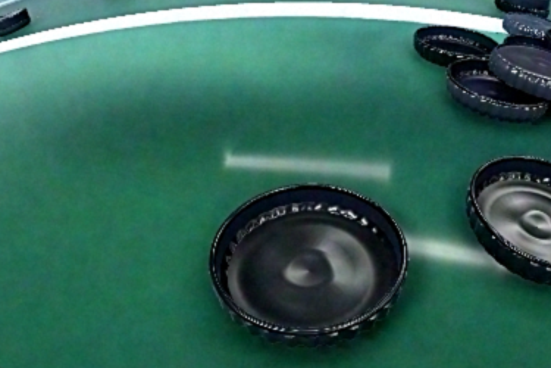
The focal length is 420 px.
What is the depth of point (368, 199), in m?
0.125
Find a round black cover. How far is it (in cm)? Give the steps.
Position in the image: (353, 262)
Opposite edges: (208, 265), (408, 265)
Size in the image = 408 − 208 = 200 px
Real size ≈ 5.3 cm
Depth = focal length × real size / size in the image = 420 × 5.3 / 200 = 11.1 cm
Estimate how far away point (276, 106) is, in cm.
19.0
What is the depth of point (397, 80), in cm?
20.5
